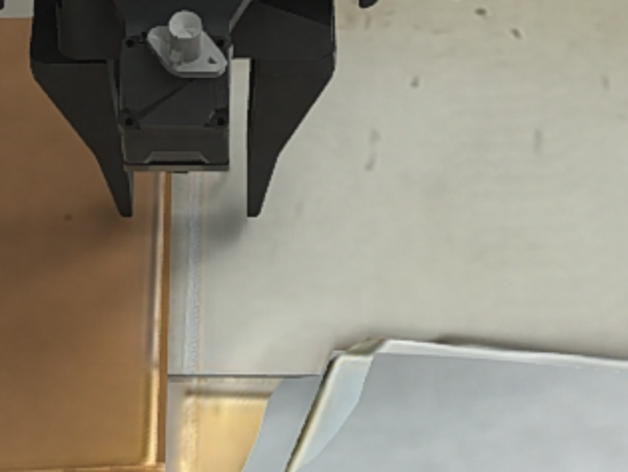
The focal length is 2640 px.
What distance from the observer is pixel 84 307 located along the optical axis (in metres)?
0.726

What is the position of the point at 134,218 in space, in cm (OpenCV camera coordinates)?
(-5.1, -0.5, 75.6)

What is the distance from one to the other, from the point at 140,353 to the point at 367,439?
7.1 centimetres

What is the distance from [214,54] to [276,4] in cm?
7.1

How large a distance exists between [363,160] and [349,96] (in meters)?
0.032

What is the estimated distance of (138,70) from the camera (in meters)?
0.612

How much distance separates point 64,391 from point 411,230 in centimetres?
11.5

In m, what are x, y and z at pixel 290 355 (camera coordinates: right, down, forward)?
(-0.006, 0.032, 0.712)

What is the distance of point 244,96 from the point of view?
0.805 meters

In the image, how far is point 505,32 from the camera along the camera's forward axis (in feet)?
2.704

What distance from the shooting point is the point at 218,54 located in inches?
24.08

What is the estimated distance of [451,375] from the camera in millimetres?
692

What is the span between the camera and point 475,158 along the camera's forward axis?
77.5 centimetres

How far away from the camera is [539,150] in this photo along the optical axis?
0.776 metres

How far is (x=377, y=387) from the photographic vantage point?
0.695 meters

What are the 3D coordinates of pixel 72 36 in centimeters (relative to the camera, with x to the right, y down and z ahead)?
(-6.2, -5.1, 67.8)

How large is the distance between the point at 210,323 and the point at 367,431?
0.066 meters
